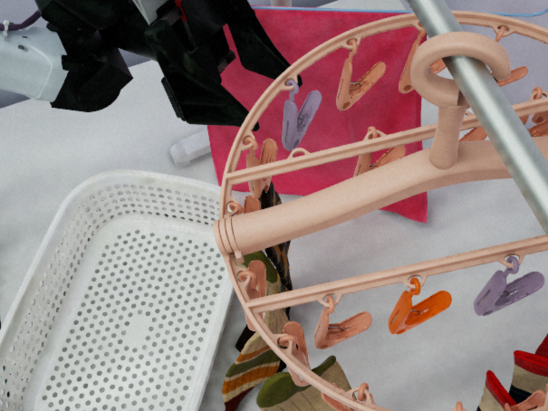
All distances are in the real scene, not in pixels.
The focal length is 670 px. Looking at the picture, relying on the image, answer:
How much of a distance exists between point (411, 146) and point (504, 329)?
246 mm

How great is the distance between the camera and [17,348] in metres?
0.762

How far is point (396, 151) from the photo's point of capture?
55.3cm

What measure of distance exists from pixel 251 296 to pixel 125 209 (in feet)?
1.429

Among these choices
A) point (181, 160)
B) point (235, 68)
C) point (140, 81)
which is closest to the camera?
point (235, 68)

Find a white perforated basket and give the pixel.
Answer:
(75, 293)

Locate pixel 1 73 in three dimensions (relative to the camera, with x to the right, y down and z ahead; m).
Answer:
(-0.257, -0.124, 0.625)

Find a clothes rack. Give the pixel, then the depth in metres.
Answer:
(542, 186), 0.303 metres

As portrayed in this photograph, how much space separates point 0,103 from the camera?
1.077 metres

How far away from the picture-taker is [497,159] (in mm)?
438

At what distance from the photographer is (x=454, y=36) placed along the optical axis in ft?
1.114

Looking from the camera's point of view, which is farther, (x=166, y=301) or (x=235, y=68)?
(x=166, y=301)

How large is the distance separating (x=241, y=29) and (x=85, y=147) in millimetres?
442

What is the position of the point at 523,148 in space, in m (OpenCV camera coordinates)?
(0.117, -0.027, 0.313)

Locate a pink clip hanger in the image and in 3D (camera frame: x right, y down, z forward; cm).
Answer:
[367,196], at (6.3, -0.6, 45.1)

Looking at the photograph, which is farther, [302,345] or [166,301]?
[166,301]

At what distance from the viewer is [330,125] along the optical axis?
802 millimetres

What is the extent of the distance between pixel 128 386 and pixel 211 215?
0.764 feet

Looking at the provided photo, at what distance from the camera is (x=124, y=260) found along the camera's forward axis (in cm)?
87.4

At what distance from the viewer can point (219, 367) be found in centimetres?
79.4
